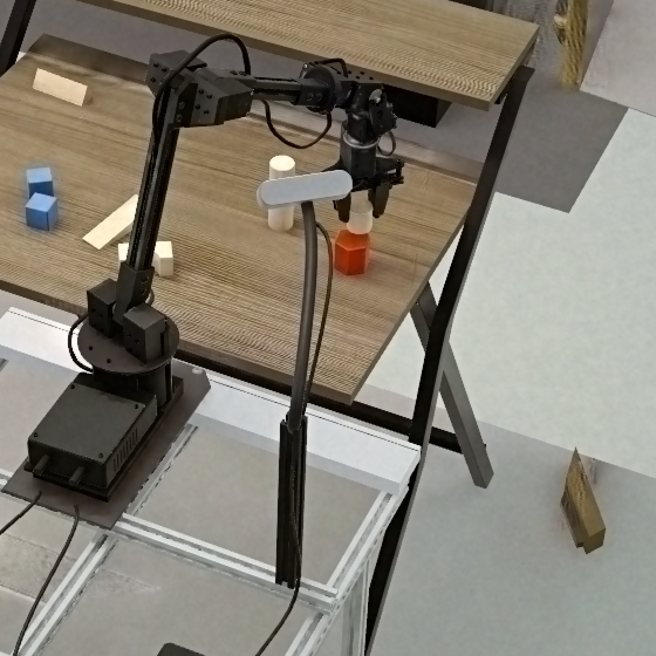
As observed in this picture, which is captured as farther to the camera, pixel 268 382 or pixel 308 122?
pixel 268 382

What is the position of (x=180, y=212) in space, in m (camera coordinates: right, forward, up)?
(-0.175, 2.507, 0.137)

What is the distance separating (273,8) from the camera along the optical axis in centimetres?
259.9

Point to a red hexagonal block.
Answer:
(357, 261)

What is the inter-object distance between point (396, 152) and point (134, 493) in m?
0.655

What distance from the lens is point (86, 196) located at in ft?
8.280

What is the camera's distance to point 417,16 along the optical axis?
2.597 meters

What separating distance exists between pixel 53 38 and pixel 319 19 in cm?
39.3

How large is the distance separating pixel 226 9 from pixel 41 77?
0.263m

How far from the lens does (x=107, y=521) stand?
213.1cm

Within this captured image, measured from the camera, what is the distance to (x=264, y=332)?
2.356m

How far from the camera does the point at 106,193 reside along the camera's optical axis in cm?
252.8

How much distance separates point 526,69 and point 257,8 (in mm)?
341

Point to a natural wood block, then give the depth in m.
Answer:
(95, 238), 2.458 m

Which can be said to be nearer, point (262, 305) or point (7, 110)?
point (262, 305)

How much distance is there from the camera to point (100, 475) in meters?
2.116

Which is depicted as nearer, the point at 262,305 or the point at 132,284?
the point at 132,284

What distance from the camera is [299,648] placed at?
2061 mm

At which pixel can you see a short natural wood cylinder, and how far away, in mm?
[357,214], 2386 mm

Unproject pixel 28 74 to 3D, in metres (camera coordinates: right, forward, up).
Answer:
(-0.384, 2.703, 0.326)

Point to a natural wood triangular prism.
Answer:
(81, 90)
